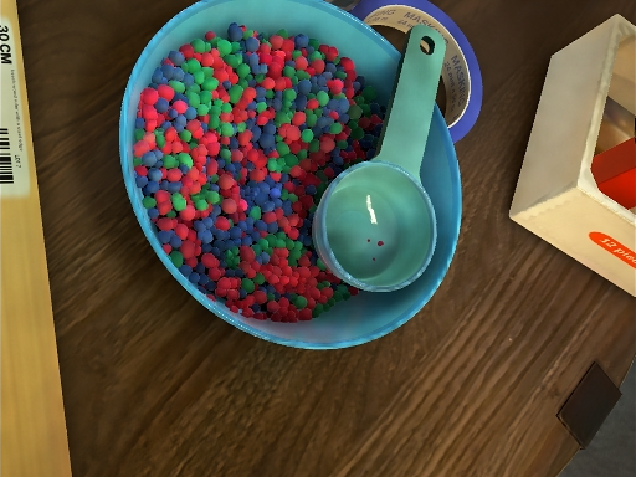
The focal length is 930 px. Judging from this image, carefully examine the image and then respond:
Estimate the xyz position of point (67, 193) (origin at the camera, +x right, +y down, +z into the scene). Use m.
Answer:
(-0.118, -0.021, 0.439)

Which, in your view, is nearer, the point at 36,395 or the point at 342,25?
the point at 36,395

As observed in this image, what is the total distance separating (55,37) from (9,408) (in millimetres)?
182

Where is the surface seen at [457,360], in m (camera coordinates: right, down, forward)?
(0.078, 0.068, 0.518)

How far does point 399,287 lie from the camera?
43.8cm

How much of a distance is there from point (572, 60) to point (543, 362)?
19.4cm

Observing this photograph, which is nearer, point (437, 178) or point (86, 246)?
point (86, 246)

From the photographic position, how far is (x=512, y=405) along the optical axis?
0.53 metres

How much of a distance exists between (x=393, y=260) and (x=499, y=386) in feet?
0.38

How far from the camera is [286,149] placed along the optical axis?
460 mm

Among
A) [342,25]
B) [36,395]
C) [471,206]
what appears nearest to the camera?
[36,395]

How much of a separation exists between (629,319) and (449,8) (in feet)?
0.75

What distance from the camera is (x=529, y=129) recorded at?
1.952ft

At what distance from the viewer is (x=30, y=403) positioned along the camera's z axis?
1.316 feet

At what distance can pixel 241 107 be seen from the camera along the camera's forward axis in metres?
0.45

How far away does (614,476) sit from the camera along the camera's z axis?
1.40 m

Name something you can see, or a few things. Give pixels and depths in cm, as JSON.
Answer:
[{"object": "teal measuring scoop", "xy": [352, 200], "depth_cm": 46.7}]

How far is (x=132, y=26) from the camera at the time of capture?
48.0 cm
